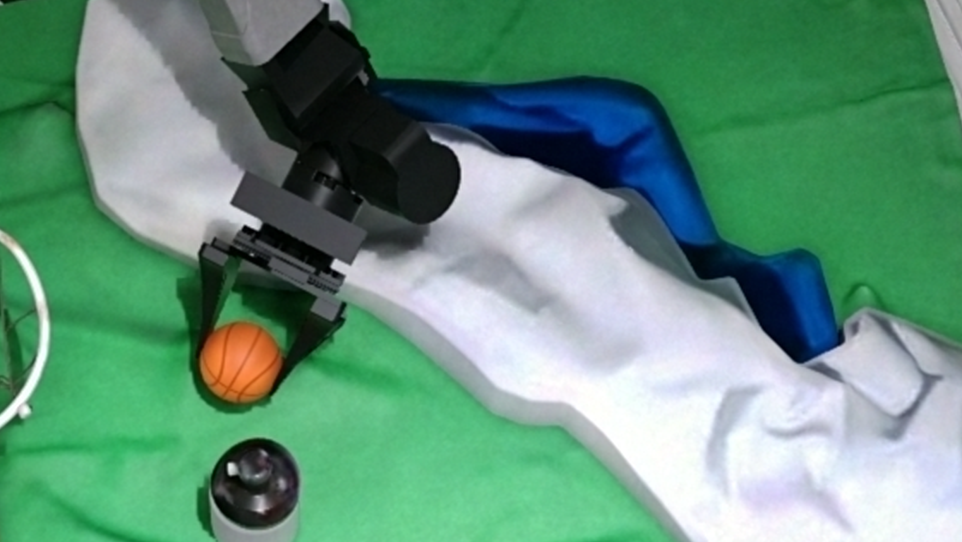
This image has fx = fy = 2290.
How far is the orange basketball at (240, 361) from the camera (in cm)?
164.8
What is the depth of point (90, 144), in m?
1.75
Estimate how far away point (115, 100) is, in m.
1.77
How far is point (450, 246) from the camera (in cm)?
171.7
